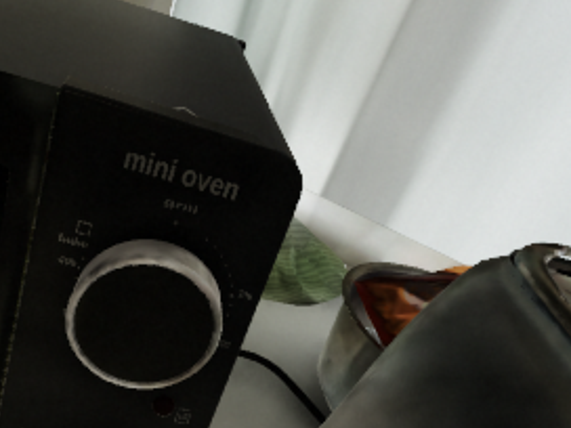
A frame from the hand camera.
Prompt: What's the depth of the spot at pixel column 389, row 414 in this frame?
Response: Approximately 20.4 centimetres

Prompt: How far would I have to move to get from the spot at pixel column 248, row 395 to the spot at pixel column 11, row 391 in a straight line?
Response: Approximately 21.6 centimetres

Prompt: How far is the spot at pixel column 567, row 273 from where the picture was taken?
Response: Approximately 21.6 centimetres

